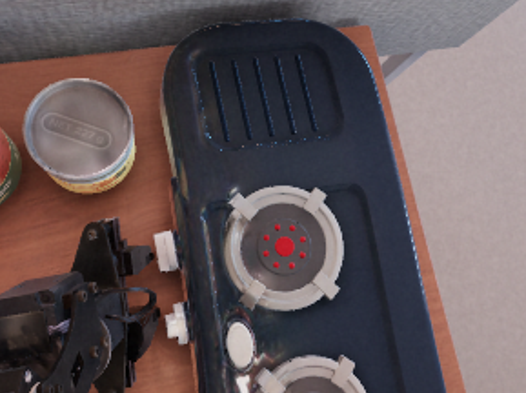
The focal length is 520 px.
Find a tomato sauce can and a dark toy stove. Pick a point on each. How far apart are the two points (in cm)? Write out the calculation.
Tomato sauce can: pixel (2, 179), depth ≈ 33.1 cm
Dark toy stove: pixel (275, 144), depth ≈ 36.2 cm
Difference across the image ≈ 17.7 cm
Depth difference = 36.2 − 33.1 = 3.1 cm
Total distance = √(difference across the image² + depth difference²) = √(17.7² + 3.1²) = 18.0 cm
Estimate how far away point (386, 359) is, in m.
0.347
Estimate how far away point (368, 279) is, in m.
0.356
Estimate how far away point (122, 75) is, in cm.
39.6
